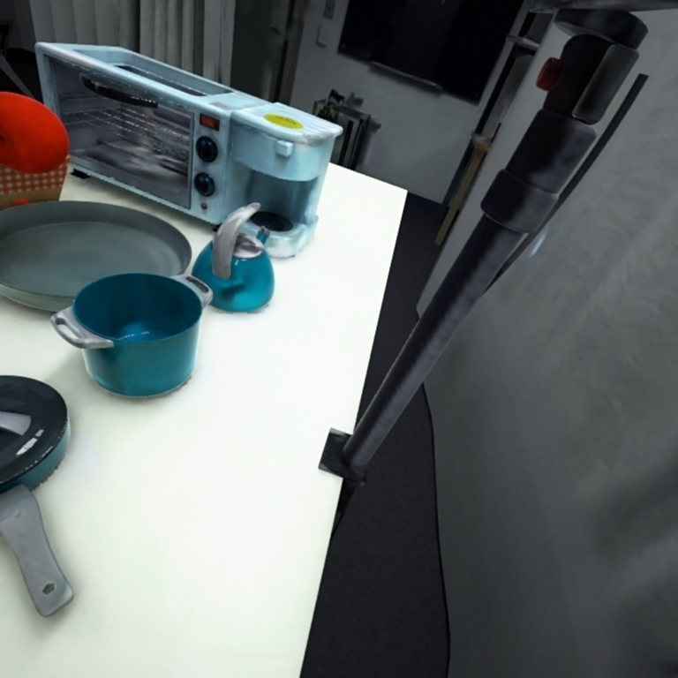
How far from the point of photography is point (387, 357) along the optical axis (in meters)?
1.854

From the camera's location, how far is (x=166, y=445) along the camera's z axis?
0.362 m

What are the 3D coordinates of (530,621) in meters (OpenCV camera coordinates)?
(0.361, 0.533, 0.730)

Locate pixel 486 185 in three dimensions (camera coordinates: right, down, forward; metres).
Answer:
(0.651, -0.674, 1.702)

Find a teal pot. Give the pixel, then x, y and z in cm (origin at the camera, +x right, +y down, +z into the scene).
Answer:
(131,353), at (-18.6, 1.3, 34.7)

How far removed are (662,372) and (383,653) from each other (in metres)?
0.886

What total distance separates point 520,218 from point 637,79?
7.9 centimetres

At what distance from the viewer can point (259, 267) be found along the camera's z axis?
52.8 centimetres

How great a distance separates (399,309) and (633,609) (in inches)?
70.24

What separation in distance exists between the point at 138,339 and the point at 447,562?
3.473ft

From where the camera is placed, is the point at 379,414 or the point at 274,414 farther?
the point at 274,414

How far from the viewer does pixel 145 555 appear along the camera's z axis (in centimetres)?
29.0

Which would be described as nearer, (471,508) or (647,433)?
(647,433)

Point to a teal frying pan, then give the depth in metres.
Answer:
[26,546], 0.253 metres

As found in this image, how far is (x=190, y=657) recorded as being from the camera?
0.254 meters

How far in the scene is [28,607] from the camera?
0.251m

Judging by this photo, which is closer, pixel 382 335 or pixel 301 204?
pixel 301 204

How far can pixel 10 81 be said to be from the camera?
415 mm

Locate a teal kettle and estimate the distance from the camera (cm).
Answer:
[256, 281], 52.8 cm

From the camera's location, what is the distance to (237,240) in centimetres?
52.7
